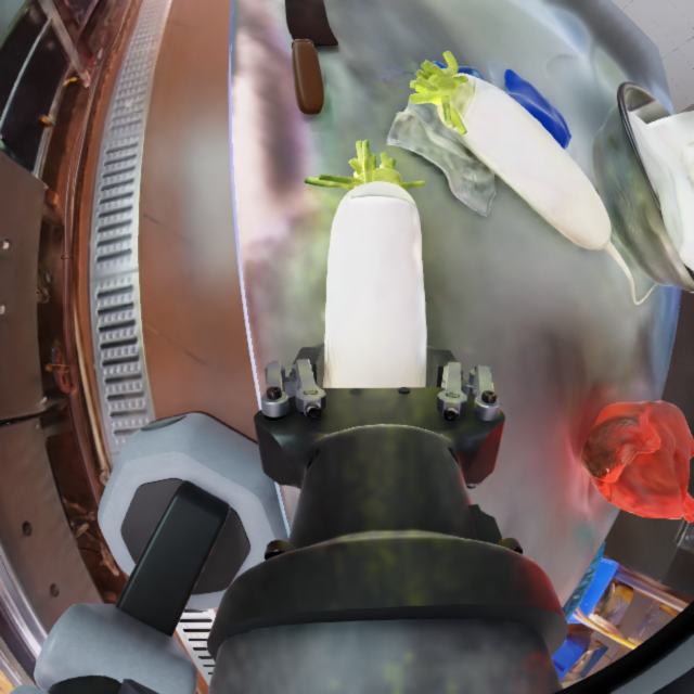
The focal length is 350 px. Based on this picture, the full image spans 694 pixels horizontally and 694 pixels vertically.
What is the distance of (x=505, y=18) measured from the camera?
13.60 inches

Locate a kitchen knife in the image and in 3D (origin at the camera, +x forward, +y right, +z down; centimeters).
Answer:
(306,35), at (26.7, -4.4, -34.0)

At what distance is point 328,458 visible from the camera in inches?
3.39

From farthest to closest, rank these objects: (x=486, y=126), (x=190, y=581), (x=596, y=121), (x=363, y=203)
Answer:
(x=190, y=581) > (x=596, y=121) > (x=486, y=126) > (x=363, y=203)

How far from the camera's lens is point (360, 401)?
0.132 m

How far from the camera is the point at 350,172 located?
0.277 meters

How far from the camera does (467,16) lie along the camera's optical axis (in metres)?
0.327

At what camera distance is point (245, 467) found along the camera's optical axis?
776mm

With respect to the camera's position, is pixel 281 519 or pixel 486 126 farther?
pixel 281 519

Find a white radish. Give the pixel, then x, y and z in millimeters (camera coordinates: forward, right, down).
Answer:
[369, 288], at (189, 12, -32)

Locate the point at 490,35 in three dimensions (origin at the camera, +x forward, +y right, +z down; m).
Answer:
(0.332, 0.213, -0.462)

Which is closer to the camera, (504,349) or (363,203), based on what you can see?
(363,203)

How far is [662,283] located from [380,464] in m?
0.497

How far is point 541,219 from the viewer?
317mm

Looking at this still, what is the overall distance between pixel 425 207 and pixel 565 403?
0.247m

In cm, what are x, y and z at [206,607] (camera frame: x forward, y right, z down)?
(68.6, -37.6, 69.8)

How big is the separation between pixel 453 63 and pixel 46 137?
1418 mm

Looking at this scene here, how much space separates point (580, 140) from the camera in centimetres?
34.7

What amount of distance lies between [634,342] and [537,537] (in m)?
0.278
